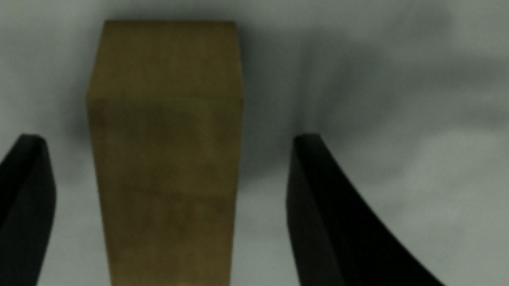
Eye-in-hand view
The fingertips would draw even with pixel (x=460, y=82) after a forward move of 10 mm.
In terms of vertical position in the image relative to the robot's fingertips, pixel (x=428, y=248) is further down.
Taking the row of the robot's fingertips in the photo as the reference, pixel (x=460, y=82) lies above it.
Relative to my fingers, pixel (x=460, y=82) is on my right.
